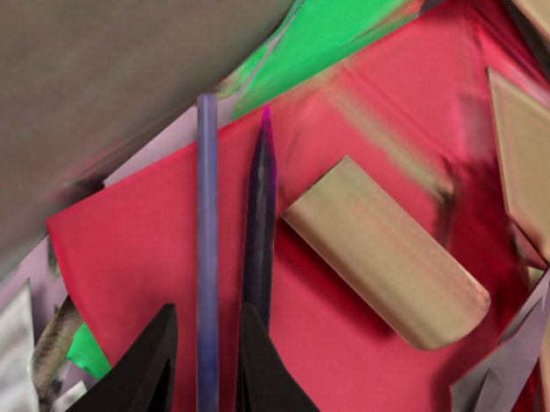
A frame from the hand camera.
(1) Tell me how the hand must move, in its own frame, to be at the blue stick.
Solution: 0.001 m to the left, 0.003 m up and 0.028 m forward.
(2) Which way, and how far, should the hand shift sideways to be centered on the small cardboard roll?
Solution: Maybe 0.072 m to the right.
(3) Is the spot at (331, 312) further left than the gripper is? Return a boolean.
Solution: false
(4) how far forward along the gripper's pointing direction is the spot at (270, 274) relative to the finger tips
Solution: Looks like 0.024 m.
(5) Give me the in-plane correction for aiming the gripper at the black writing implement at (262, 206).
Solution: 0.018 m to the right and 0.018 m up.
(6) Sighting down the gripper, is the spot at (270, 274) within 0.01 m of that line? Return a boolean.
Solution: false
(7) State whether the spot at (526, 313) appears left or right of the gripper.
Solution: Right, as far as I can tell.
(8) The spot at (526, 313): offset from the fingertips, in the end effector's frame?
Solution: You'd move 0.118 m to the right, 0.019 m down and 0.019 m forward.
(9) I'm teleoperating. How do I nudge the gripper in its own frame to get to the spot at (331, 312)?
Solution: Using the gripper's own axes, the move from the fingertips to the spot at (331, 312) is 0.048 m to the right, 0.031 m down and 0.030 m forward.
